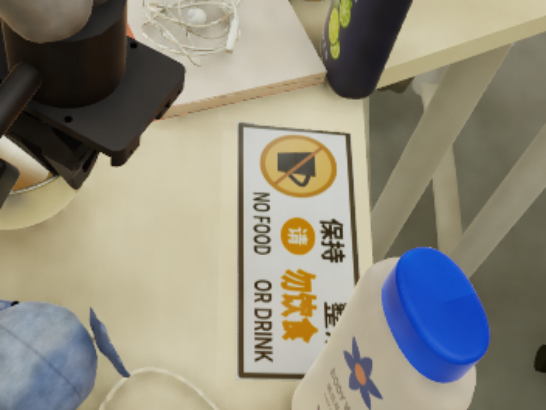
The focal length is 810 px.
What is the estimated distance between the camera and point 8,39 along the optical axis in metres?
0.358

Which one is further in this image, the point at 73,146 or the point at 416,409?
the point at 73,146

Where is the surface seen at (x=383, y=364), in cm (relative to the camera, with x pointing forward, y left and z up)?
(34.4, -4.7, -6.8)

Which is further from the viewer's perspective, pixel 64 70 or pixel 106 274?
pixel 106 274

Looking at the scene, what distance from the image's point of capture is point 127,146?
1.239ft

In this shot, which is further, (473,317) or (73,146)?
(73,146)

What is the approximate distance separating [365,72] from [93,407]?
0.314m

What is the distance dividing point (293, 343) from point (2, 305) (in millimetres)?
185

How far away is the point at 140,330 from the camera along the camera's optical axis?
0.512 meters

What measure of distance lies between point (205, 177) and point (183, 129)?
0.147ft

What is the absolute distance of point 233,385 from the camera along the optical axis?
503 millimetres

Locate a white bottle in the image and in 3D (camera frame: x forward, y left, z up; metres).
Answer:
[366,407], at (0.371, -0.043, -0.093)

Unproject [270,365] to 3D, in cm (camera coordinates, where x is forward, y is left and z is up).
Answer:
(51.4, 0.2, -10.3)

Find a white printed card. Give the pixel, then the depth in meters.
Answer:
[300, 295], 0.543 meters

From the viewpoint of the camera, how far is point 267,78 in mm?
623

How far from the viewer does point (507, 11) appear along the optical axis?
727mm

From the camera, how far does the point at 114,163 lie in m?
0.382

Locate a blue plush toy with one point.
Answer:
(36, 375)

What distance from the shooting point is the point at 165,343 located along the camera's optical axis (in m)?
0.510

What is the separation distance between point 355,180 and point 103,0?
0.951 ft
